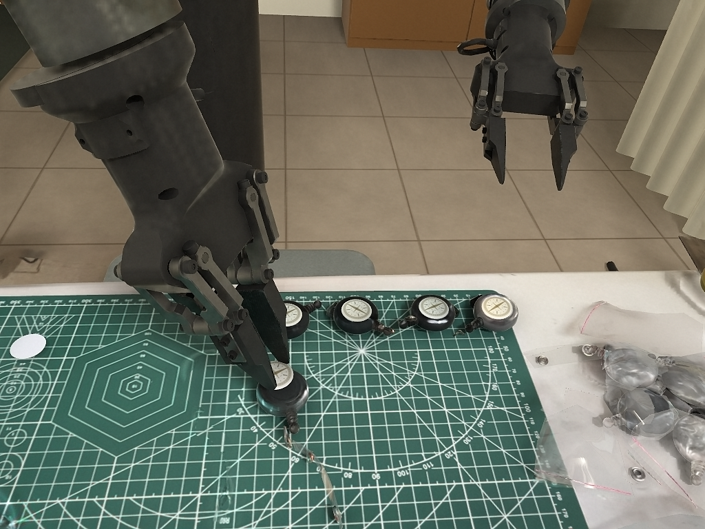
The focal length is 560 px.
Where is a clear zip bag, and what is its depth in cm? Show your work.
Position in the image: (580, 444)
Edge pixels: (537, 438), (621, 454)
Apparent size = √((621 - 537)² + (454 - 438)²) = 86 px
Actual size ≈ 5.1 cm
Distance from the camera = focal length · actual size / apparent size = 560 · 5.1 / 86 = 33.2 cm
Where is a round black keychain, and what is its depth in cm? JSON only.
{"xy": [356, 308], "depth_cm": 40.4}
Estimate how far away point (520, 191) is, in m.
1.96
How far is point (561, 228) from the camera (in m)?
1.81
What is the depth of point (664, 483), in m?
0.34
